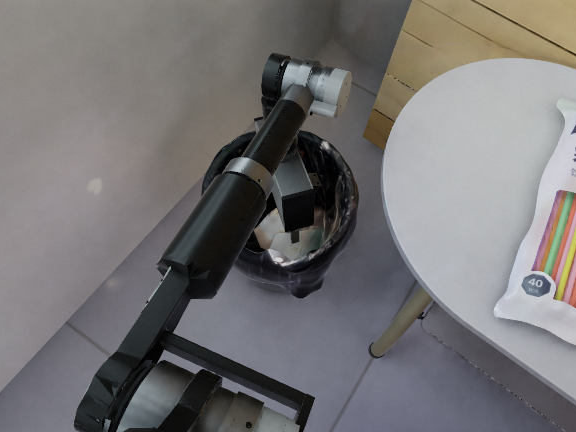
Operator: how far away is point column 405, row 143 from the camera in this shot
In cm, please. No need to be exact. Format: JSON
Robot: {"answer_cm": 53}
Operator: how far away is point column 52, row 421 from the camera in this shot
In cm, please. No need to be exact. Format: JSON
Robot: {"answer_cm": 78}
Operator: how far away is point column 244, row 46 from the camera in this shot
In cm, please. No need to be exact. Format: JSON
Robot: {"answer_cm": 81}
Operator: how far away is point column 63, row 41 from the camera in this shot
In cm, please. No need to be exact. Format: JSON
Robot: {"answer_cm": 50}
